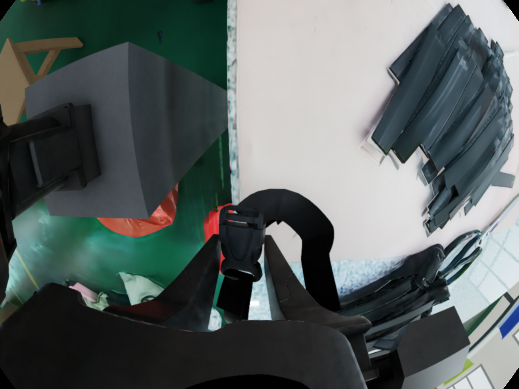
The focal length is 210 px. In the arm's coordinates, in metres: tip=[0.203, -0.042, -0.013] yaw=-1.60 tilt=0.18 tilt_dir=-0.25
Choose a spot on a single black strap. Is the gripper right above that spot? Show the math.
Single black strap: pixel (499, 182)
Going straight down, the gripper lands at: (241, 213)
Offset right in the image ≈ 0.338 m
Offset up in the image ≈ 0.028 m
Image right, in the arm's axes = (cos(yaw), sin(yaw)) = (cos(-1.60), sin(-1.60)) = (-0.029, -1.000)
Image up, in the arm's axes = (-sin(yaw), cos(yaw)) = (1.000, -0.029)
Move = offset right * image right + offset up * image up = 0.338 * (-0.029, -1.000) + 0.028 * (1.000, -0.029) = (0.018, -0.339) m
Target = tip + move = (0.203, -0.042) + (0.018, -0.339) = (0.221, -0.381) m
Distance to move = sqrt(0.018^2 + (-0.339)^2) = 0.339 m
Lined up (within 0.02 m)? 0.339 >= 0.02, so no
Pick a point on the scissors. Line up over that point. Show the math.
Scissors: pixel (502, 216)
Going straight down, the gripper lands at: (241, 213)
Offset right in the image ≈ 0.390 m
Offset up in the image ≈ -0.026 m
Image right, in the arm's axes = (cos(yaw), sin(yaw)) = (cos(-1.60), sin(-1.60)) = (-0.029, -1.000)
Image up, in the arm's axes = (-sin(yaw), cos(yaw)) = (1.000, -0.029)
Move = offset right * image right + offset up * image up = 0.390 * (-0.029, -1.000) + (-0.026) * (1.000, -0.029) = (-0.037, -0.389) m
Target = tip + move = (0.203, -0.042) + (-0.037, -0.389) = (0.166, -0.431) m
Distance to move = sqrt((-0.037)^2 + (-0.389)^2) = 0.391 m
Lined up to begin with (within 0.02 m)? 0.391 >= 0.02, so no
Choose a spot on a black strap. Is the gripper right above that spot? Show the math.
Black strap: pixel (462, 129)
Going straight down, the gripper lands at: (241, 213)
Offset right in the image ≈ 0.192 m
Offset up in the image ≈ 0.080 m
Image right, in the arm's axes = (cos(yaw), sin(yaw)) = (cos(-1.60), sin(-1.60)) = (-0.029, -1.000)
Image up, in the arm's axes = (-sin(yaw), cos(yaw)) = (1.000, -0.029)
Move = offset right * image right + offset up * image up = 0.192 * (-0.029, -1.000) + 0.080 * (1.000, -0.029) = (0.074, -0.194) m
Target = tip + move = (0.203, -0.042) + (0.074, -0.194) = (0.277, -0.236) m
Distance to move = sqrt(0.074^2 + (-0.194)^2) = 0.208 m
Lined up (within 0.02 m)? 0.208 >= 0.02, so no
